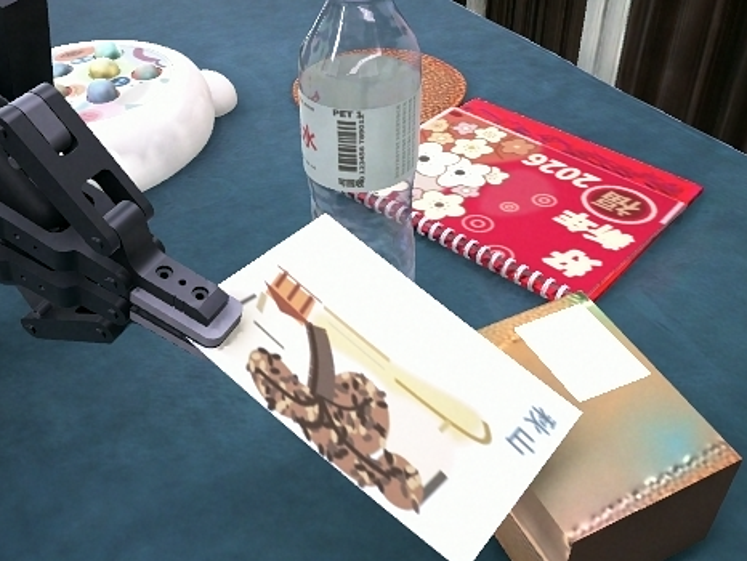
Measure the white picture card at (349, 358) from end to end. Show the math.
Physical span ≈ 14.0 cm
Opposite edges: (238, 271), (522, 492)
Span in the image = √((522 − 238)² + (492 − 271)²) = 360 px
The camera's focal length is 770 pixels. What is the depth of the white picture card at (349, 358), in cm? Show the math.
Distance = focal length × physical span / span in the image = 770 × 14.0 / 360 = 29.9 cm
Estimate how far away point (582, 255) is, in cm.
50.0
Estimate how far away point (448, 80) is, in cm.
70.0
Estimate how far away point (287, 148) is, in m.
0.626
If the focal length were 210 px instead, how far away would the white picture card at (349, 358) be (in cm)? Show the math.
Distance = focal length × physical span / span in the image = 210 × 14.0 / 360 = 8.2 cm
